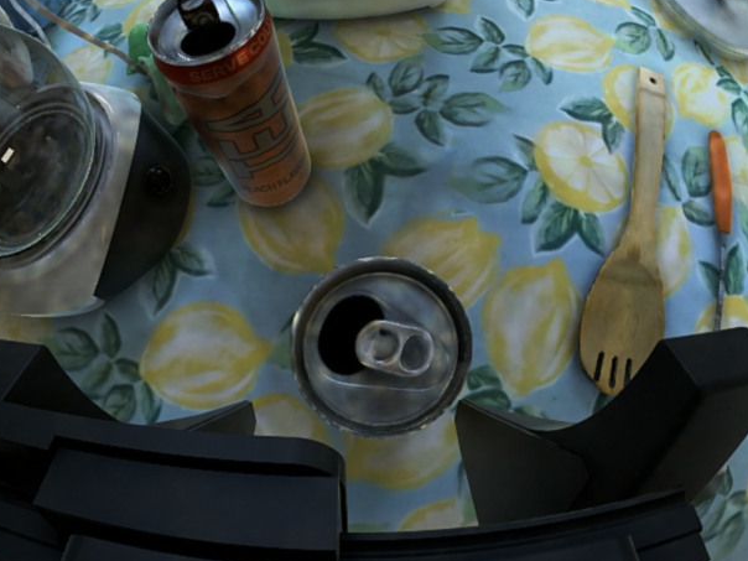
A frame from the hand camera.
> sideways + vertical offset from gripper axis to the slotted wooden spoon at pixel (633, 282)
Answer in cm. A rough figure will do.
right: 19, down: 3
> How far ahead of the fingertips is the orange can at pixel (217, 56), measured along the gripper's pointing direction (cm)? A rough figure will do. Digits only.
8
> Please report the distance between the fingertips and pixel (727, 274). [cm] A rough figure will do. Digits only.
32
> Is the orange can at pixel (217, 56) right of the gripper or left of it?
left
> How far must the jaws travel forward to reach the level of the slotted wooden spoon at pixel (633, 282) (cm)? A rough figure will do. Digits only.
12
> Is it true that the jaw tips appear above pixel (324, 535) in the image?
yes
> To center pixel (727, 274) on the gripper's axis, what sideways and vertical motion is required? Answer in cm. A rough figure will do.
right: 29, down: 3
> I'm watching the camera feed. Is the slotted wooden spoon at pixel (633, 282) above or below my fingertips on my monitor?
above
